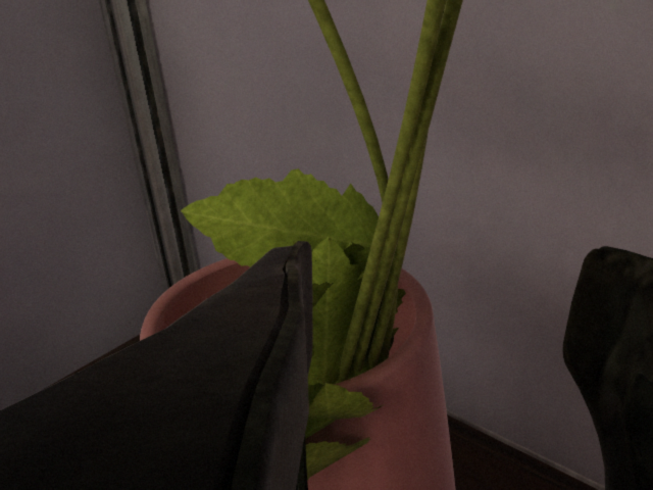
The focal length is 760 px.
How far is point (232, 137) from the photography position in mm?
669

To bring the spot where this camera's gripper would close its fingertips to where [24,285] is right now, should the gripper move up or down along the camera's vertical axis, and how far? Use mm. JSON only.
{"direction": "down", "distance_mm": 31}

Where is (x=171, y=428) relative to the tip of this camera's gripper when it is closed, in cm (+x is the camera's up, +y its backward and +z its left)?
(-0.2, 5.4, 2.1)

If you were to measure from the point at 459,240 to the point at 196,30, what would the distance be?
0.292m

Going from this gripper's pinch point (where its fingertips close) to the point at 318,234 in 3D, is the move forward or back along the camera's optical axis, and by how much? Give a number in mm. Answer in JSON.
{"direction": "forward", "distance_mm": 91}

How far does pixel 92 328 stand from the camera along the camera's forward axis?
0.757m

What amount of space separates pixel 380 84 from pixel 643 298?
1.520 ft

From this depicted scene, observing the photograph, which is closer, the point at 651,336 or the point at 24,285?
the point at 651,336

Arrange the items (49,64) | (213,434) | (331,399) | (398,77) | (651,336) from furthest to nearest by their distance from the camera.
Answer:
(49,64), (398,77), (331,399), (651,336), (213,434)

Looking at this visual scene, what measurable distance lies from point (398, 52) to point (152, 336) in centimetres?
47.4

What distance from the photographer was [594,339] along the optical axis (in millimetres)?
86

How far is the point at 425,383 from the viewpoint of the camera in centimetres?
21.3

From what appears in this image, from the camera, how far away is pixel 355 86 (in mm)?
158

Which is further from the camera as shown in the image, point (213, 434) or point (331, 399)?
point (331, 399)

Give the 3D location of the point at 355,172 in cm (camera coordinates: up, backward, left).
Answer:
(5.5, -57.7, -2.2)

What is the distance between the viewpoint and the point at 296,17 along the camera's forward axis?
1.819 ft

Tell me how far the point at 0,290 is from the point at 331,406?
575 mm

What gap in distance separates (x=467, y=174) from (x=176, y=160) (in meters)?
0.338

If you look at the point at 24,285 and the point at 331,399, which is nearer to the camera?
the point at 331,399

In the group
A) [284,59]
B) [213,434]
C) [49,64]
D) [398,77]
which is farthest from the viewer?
[49,64]

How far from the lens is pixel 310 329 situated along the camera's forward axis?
0.089 meters

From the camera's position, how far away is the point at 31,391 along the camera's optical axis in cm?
72.5

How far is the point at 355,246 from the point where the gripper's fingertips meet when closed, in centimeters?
9.1

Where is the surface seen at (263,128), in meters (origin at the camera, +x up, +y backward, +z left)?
(0.097, -0.633, 0.052)

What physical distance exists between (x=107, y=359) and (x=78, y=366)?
75.8 centimetres

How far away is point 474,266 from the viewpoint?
53.1 cm

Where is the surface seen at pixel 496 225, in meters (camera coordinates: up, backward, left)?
(0.013, -0.503, -0.112)
